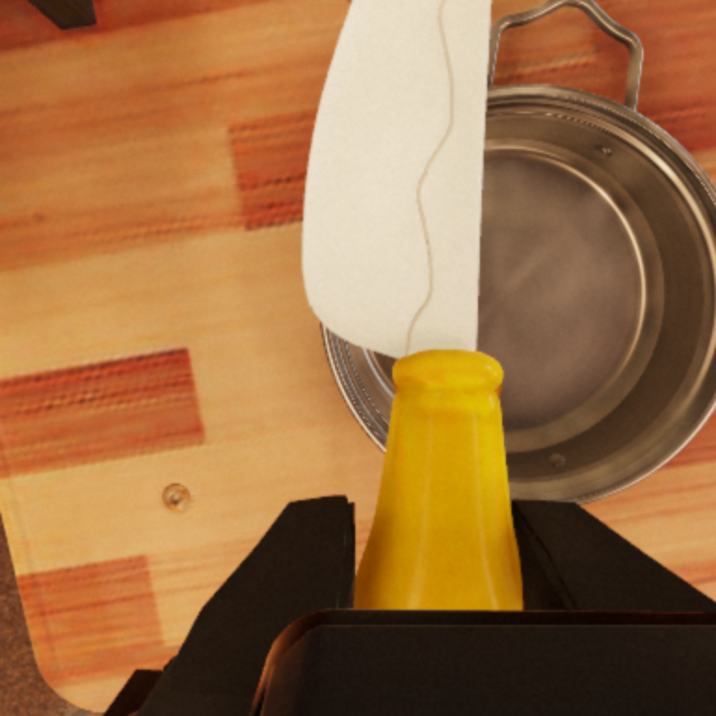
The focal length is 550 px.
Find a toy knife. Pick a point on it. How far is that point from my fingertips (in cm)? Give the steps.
Where the fingertips would meet: at (436, 572), depth ~ 8.7 cm
Toy knife: at (413, 160), depth ~ 7.9 cm
Ahead = object depth - fingertip depth = 7.9 - 8.7 = -0.8 cm
Right of the fingertips ~ -0.4 cm
Down from the fingertips ~ -6.2 cm
Distance = sqrt(ahead**2 + right**2 + down**2) = sqrt((-0.8)**2 + (-0.4)**2 + (-6.2)**2) = 6.3 cm
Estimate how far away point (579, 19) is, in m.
0.150
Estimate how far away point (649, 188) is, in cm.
13.7
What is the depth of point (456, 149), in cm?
7.8
